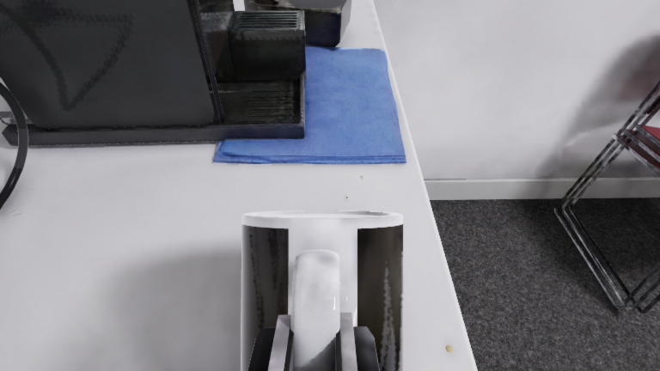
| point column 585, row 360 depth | 112.3cm. |
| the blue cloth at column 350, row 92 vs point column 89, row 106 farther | The blue cloth at column 350, row 92. |
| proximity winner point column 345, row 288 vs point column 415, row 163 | Point column 345, row 288. |
